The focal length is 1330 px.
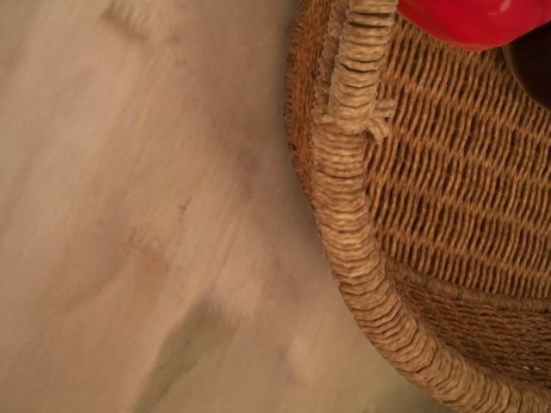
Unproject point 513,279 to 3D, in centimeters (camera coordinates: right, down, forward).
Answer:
(11.6, 3.6, 65.0)

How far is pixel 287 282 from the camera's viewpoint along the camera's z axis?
0.566 metres

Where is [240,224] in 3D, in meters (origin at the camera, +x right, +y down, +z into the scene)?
(-0.014, 0.008, 0.545)

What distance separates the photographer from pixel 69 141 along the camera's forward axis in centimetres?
48.8

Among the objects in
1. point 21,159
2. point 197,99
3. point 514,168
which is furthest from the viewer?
point 514,168

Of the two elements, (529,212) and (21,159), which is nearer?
(21,159)

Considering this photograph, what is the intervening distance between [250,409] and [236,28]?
0.526 ft

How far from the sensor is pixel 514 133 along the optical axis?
2.081 feet

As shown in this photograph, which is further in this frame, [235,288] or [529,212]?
[529,212]

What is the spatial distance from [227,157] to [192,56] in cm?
4.5

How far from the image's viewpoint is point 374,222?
58.5 cm

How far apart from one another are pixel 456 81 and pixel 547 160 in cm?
8.1

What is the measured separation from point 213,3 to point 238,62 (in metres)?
0.026

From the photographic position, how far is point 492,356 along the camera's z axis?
0.585 m

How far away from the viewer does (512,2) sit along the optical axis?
515 mm

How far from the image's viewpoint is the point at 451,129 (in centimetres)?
60.4

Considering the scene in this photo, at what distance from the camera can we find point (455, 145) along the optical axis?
0.608 m
